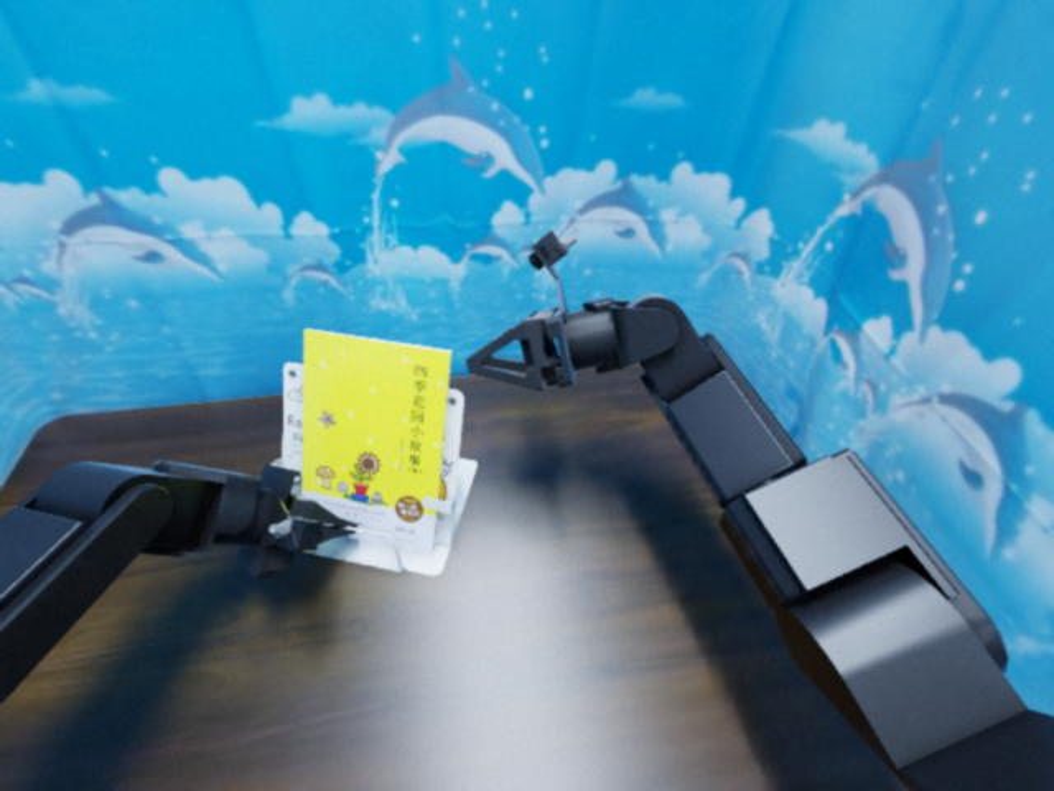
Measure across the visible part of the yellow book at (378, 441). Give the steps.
Real size ≈ 16.2 cm
Endpoints: (303, 435), (442, 447)
Size in the image = sqrt((442 - 303)^2 + (447 - 435)^2) = 140 px
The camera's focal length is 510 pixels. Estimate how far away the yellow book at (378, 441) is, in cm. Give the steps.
Distance = focal length * real size / size in the image = 510 * 16.2 / 140 = 59.0 cm
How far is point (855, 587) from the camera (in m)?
0.36
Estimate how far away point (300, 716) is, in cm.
47.5
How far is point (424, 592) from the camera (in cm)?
55.9
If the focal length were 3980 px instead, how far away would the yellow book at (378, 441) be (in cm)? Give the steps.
Distance = focal length * real size / size in the image = 3980 * 16.2 / 140 = 460.5 cm
